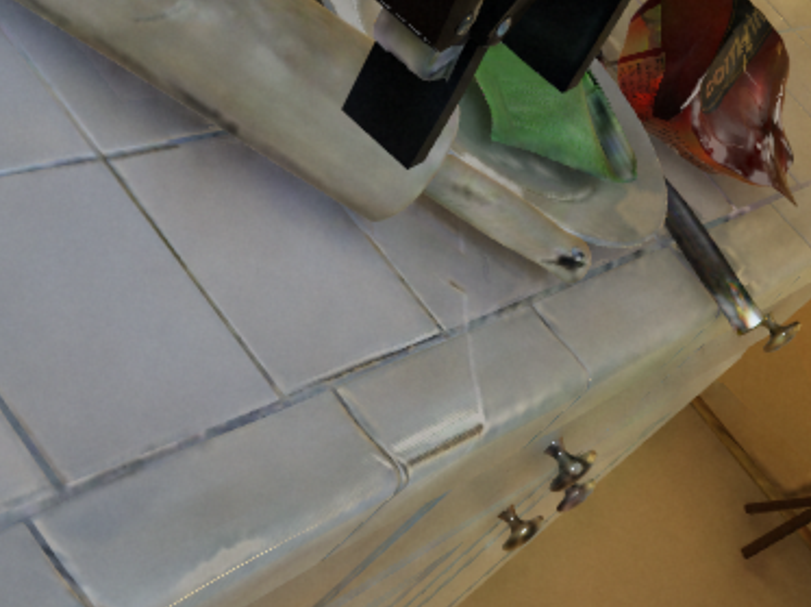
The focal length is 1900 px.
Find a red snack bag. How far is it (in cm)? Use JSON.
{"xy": [681, 94], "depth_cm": 96.2}
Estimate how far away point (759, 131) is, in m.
1.01
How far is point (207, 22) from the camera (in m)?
0.67
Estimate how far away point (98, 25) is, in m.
0.66
